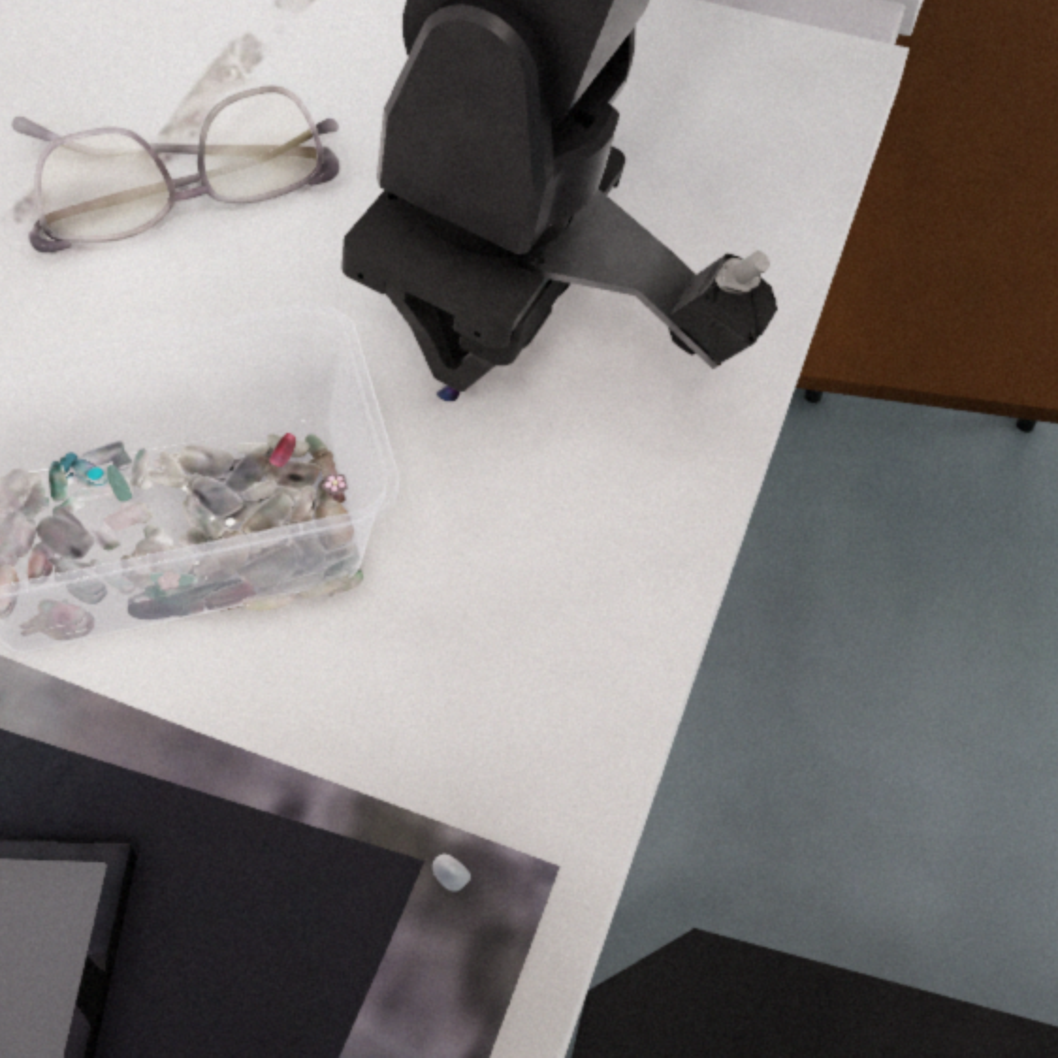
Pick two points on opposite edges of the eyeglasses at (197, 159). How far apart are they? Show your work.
Actual span: about 13.2 cm
Endpoints: (34, 184), (321, 141)
Span in pixels = sqrt((321 - 34)^2 + (184 - 141)^2) = 290 px
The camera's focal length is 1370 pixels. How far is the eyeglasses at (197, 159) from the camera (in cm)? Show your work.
Distance = focal length * actual span / span in pixels = 1370 * 13.2 / 290 = 62.4 cm
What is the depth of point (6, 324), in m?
0.598
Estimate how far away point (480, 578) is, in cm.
51.7
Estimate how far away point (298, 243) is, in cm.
63.6
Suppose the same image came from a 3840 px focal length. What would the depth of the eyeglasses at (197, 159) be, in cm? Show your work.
Distance = focal length * actual span / span in pixels = 3840 * 13.2 / 290 = 174.8 cm
